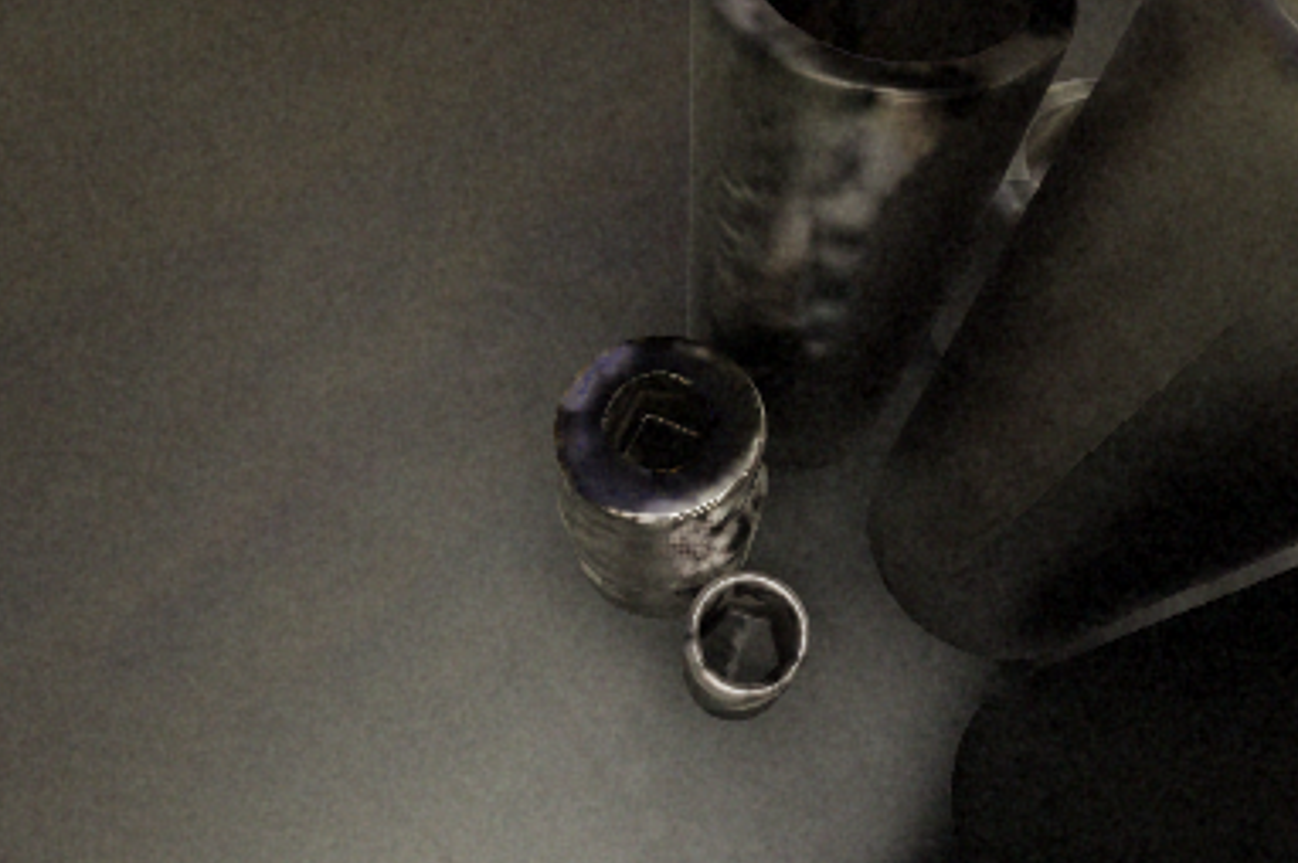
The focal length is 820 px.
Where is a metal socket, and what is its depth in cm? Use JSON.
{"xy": [922, 52], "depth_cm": 7.3}
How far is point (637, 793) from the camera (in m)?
0.086
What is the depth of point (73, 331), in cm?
10.5
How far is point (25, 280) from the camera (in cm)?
10.8
